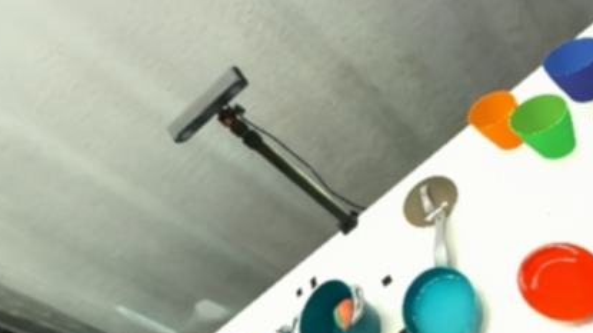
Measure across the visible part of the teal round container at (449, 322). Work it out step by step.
Physical span ~ 10.0 cm
Edges: (403, 301), (464, 275)
Apparent span = sqrt((464 - 403)**2 + (301 - 275)**2) = 66 px
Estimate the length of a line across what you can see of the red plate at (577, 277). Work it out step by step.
Physical span ~ 9.4 cm
Edges: (562, 242), (562, 321)
Apparent span = 321 - 242 = 79 px
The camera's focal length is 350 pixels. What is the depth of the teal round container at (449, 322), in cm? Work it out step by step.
Depth = focal length * physical span / apparent span = 350 * 10.0 / 66 = 53.0 cm
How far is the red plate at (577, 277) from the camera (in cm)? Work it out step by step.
Depth = focal length * physical span / apparent span = 350 * 9.4 / 79 = 41.6 cm
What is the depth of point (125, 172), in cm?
111.3
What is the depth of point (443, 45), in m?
1.043
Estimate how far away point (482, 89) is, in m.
1.128
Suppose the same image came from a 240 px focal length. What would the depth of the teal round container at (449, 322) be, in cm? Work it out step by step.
Depth = focal length * physical span / apparent span = 240 * 10.0 / 66 = 36.4 cm
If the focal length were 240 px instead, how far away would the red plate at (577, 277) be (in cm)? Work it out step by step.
Depth = focal length * physical span / apparent span = 240 * 9.4 / 79 = 28.6 cm
